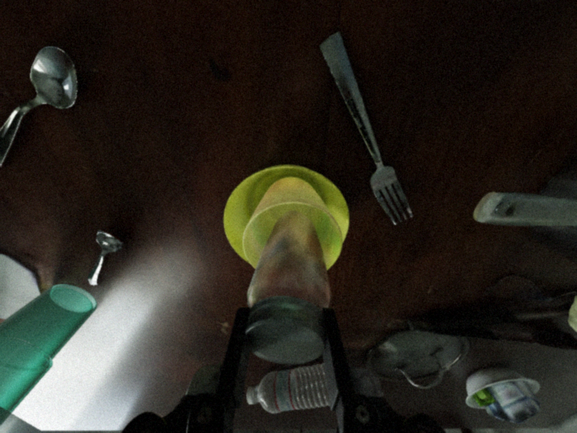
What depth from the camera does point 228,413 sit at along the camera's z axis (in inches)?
3.01

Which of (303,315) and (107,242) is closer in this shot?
(303,315)

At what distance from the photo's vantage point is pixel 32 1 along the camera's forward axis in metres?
0.150

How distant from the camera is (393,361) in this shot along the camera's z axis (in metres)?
0.390

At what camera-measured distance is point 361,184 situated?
0.222 metres

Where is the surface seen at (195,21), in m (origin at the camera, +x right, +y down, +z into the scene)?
(-0.072, -0.152, 0.156)

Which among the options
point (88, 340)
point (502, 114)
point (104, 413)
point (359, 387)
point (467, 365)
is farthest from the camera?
point (104, 413)

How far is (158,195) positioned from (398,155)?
265 millimetres

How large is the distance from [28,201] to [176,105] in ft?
0.718

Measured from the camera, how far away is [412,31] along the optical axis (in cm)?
16.0

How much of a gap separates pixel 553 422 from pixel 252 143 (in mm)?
1108

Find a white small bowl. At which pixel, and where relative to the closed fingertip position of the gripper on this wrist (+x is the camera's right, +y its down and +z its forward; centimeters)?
(502,373), offset (42.5, 25.6, 28.1)

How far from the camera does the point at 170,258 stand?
27.4cm

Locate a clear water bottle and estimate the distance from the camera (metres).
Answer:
[289, 395], 0.368 metres

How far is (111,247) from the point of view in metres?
0.260

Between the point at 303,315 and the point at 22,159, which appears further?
the point at 22,159

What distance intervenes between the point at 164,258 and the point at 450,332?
461 millimetres

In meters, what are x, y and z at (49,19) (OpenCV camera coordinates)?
(-0.186, -0.153, 0.155)

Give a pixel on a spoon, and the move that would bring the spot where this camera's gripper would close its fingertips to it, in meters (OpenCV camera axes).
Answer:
(110, 246), offset (-0.229, -0.017, 0.145)

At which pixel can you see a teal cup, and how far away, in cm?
(20, 365), 21.9 cm

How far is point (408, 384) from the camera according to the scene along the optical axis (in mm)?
459
